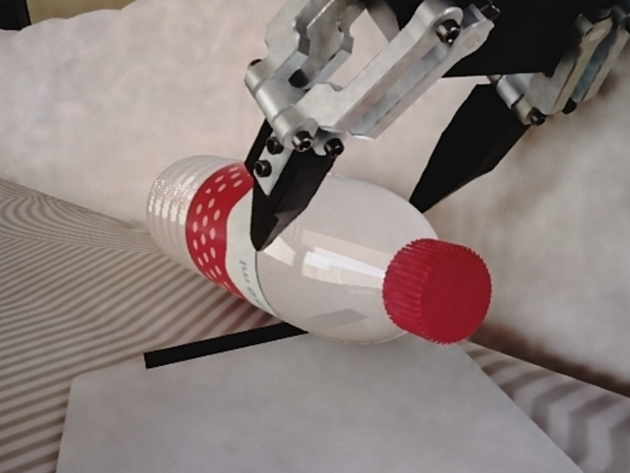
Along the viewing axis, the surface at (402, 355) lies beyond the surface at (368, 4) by 7.6 cm.
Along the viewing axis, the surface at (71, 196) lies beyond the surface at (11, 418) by 42.2 cm.
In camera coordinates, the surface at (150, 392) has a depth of 26.2 cm.
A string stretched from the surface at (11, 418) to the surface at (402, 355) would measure 13.9 cm.
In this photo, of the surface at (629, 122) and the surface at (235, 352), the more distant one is the surface at (235, 352).
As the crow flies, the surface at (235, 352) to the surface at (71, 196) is 44.7 cm.
